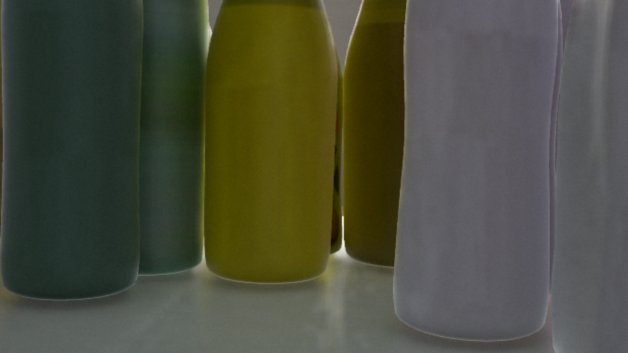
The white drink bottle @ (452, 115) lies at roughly 27.7 cm from the camera.
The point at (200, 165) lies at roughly 39.9 cm from the camera.
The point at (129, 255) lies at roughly 34.0 cm from the camera.
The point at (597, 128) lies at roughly 17.5 cm from the camera.
